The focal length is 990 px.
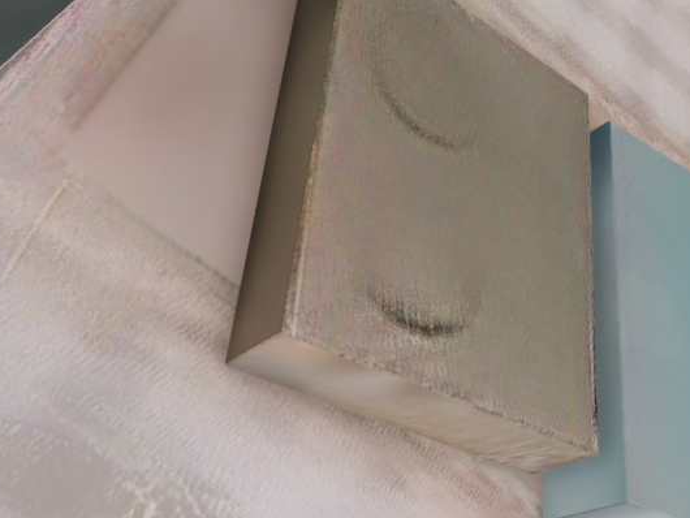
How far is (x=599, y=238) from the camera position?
0.561 m

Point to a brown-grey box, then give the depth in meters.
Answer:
(430, 207), 0.482 meters

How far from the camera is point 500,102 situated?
0.547 m

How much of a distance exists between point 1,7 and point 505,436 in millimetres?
1117

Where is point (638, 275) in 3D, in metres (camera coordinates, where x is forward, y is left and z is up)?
(0.551, -0.165, -0.009)

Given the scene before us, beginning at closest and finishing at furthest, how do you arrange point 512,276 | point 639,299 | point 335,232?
point 335,232
point 512,276
point 639,299

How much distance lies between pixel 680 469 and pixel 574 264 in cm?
12.1

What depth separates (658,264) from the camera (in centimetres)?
56.7

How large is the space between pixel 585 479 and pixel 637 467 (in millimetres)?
28

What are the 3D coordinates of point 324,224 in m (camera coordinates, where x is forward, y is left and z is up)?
(0.437, 0.009, 0.015)

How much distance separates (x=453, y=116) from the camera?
0.518 meters

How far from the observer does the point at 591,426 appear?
49.2cm

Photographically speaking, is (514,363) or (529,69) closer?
(514,363)

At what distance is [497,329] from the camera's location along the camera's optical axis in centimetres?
47.8

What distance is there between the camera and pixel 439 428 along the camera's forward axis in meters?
0.476

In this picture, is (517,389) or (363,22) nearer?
(517,389)

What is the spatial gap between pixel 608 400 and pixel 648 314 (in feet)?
0.207

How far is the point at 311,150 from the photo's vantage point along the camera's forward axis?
1.480ft
